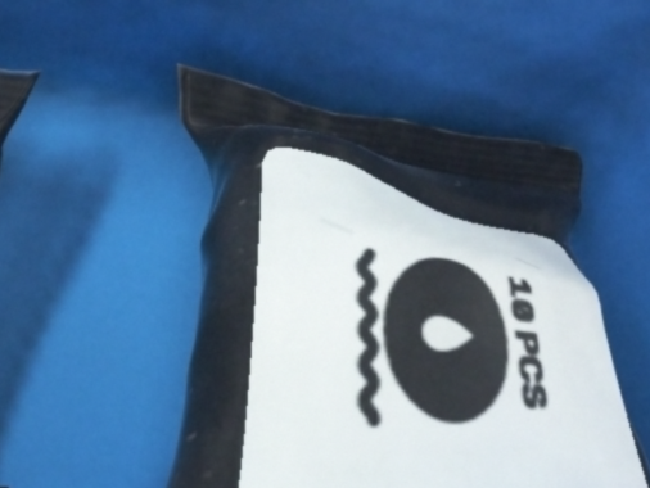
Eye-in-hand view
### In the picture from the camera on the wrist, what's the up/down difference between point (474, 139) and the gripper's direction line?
A correction of 51 mm up.

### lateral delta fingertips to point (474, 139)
For point (474, 139): 11 mm to the right.

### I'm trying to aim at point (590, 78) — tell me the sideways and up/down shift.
Move the gripper 33 mm to the right and 62 mm up.

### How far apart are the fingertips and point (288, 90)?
It's 83 mm.

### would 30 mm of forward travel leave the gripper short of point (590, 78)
Yep

